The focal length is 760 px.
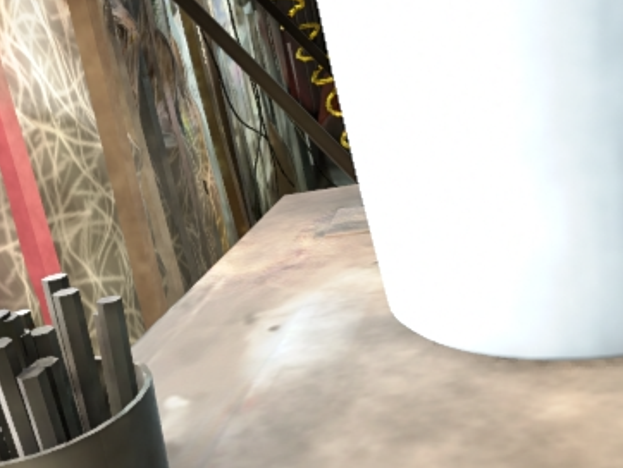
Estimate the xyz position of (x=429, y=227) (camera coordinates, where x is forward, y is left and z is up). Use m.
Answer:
(0.301, -0.046, 0.002)

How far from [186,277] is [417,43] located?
2.831 feet

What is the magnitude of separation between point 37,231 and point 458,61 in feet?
1.552

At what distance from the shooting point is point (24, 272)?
64.5cm

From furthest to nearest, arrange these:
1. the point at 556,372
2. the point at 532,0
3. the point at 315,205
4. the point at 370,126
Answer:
the point at 315,205, the point at 370,126, the point at 556,372, the point at 532,0

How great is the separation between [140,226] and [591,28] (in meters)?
0.634

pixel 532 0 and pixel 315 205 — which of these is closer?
pixel 532 0

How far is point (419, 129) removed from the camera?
0.287 metres

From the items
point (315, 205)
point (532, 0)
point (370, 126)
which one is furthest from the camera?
point (315, 205)

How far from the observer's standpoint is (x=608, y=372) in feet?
0.914

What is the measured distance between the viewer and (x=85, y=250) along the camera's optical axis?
74.5cm

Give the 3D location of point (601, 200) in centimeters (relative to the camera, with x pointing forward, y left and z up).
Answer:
(26.4, -10.0, 1.2)

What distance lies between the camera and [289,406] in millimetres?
301

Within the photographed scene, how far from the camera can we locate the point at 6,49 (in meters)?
0.662

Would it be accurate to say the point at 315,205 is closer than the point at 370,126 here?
No

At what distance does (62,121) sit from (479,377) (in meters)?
0.568

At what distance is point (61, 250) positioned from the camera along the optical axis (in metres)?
0.714

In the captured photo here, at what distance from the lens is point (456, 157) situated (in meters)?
0.280

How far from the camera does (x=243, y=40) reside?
1.849 metres

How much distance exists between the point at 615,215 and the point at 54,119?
0.586m

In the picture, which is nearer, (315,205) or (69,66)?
(315,205)

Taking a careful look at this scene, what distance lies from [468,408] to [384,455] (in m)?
0.038

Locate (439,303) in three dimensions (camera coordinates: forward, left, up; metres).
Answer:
(0.313, -0.052, -0.028)
